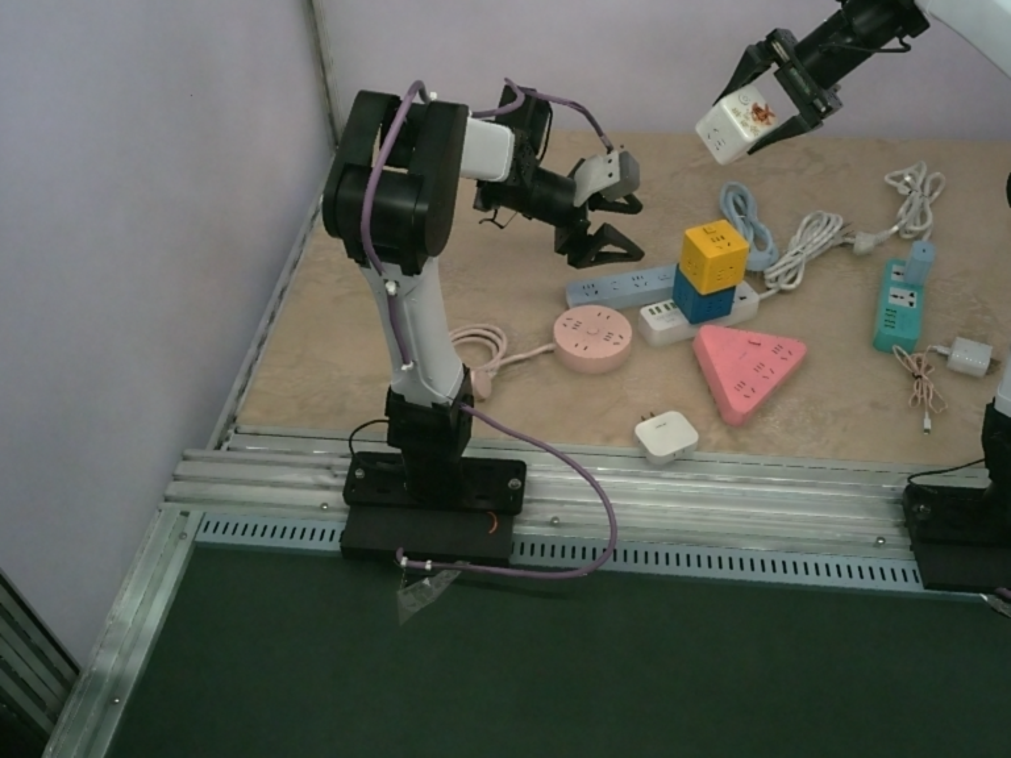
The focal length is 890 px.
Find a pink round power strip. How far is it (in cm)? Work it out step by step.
Pixel: (586, 332)
Edge pixels: (552, 339), (630, 339)
Span in pixels = 630 - 552 = 78 px
Physical span ≈ 9.9 cm
Depth = focal length × physical span / span in pixels = 890 × 9.9 / 78 = 113.0 cm
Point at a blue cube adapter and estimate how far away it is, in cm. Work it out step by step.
Pixel: (682, 296)
Edge pixels: (672, 288), (731, 311)
Span in pixels = √((731 - 672)² + (311 - 288)²) = 63 px
Physical span ≈ 8.1 cm
Depth = focal length × physical span / span in pixels = 890 × 8.1 / 63 = 114.4 cm
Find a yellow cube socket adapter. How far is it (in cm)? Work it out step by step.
Pixel: (703, 263)
Edge pixels: (679, 266), (748, 247)
Span in pixels = √((748 - 679)² + (266 - 247)²) = 72 px
Physical span ≈ 9.2 cm
Depth = focal length × physical span / span in pixels = 890 × 9.2 / 72 = 113.7 cm
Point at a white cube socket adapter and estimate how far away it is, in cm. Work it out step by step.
Pixel: (754, 117)
Edge pixels: (720, 100), (751, 146)
Span in pixels = √((751 - 720)² + (146 - 100)²) = 55 px
Physical span ≈ 5.9 cm
Depth = focal length × physical span / span in pixels = 890 × 5.9 / 55 = 95.5 cm
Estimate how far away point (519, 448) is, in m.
1.074
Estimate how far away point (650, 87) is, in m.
1.479
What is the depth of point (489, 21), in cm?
142.5
